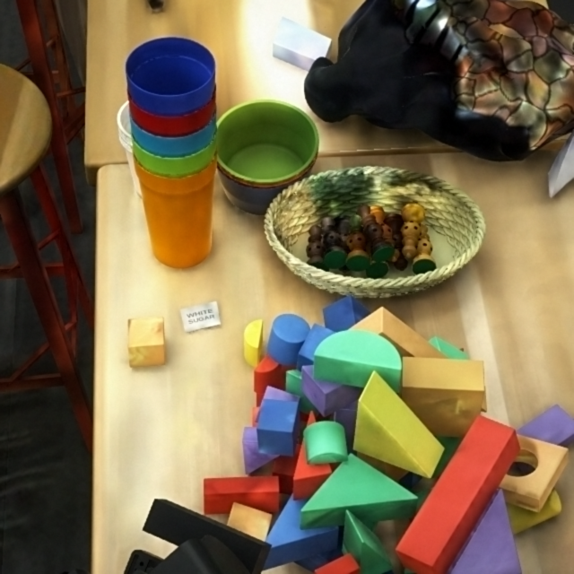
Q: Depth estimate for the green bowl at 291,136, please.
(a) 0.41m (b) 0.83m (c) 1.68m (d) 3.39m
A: c
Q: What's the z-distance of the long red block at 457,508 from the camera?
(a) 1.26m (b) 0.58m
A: a
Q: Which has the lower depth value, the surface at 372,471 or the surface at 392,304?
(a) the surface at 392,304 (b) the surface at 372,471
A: b
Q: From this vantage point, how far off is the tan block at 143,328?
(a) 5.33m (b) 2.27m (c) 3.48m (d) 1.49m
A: d
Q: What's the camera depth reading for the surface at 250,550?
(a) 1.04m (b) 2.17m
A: a
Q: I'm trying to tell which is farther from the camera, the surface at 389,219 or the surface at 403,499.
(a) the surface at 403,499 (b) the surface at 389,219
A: b
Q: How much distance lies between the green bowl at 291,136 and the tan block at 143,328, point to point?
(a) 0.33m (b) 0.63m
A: a
